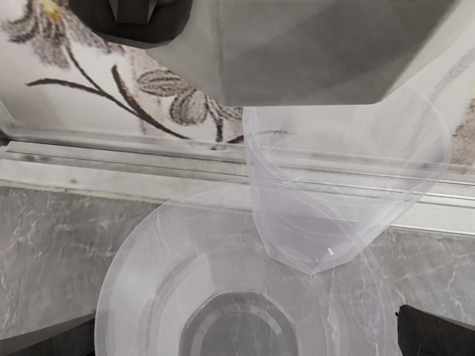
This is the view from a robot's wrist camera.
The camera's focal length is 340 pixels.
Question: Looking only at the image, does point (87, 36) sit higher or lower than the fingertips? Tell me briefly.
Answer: Point (87, 36) is higher in the image.

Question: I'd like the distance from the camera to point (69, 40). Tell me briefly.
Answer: That's 24.4 cm.

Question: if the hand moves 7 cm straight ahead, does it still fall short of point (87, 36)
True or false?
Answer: True.

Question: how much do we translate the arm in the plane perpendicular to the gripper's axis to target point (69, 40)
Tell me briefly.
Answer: It needs 12.5 cm to the left and 12.8 cm up.

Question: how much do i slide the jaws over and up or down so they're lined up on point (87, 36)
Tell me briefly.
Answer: Go 11.1 cm to the left and 13.0 cm up.

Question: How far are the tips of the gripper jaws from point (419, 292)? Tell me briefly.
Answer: The fingertips are 12.3 cm from point (419, 292).

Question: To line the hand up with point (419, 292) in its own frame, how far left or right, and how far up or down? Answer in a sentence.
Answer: The gripper should go 9.6 cm to the right and 2.4 cm down.

